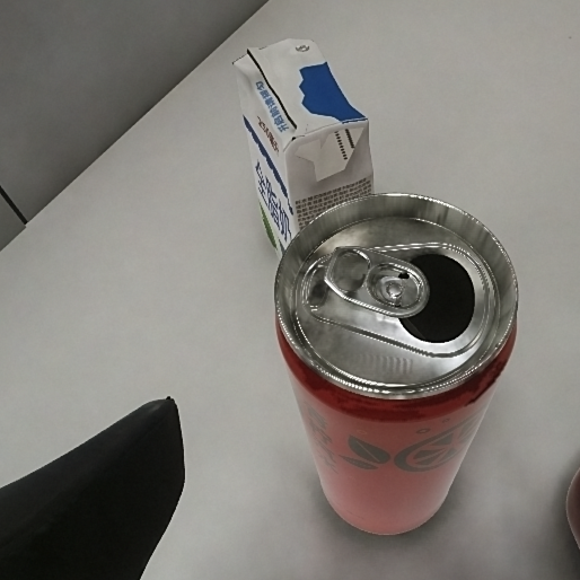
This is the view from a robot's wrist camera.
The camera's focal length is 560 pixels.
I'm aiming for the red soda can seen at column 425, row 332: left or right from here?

right

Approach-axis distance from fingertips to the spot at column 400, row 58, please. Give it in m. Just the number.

0.338

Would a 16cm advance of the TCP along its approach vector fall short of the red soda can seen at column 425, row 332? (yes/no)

no

